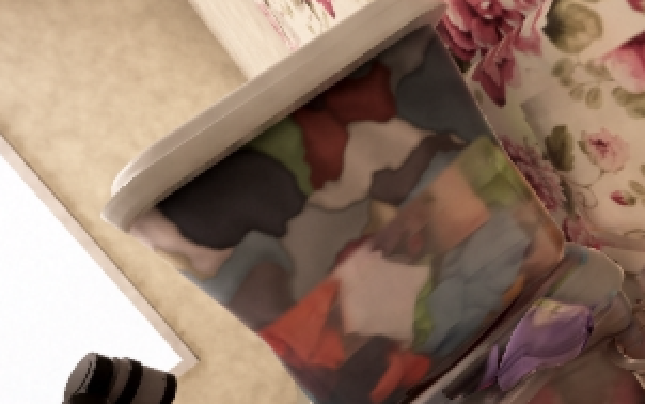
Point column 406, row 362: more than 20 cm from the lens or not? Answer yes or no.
yes
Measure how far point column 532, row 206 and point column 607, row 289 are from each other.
Close to 9.2 cm.
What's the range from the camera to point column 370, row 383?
Its depth is about 35.9 cm.
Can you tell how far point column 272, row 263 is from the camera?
Roughly 35.1 cm from the viewpoint.
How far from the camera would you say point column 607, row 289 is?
33.4 cm or so.
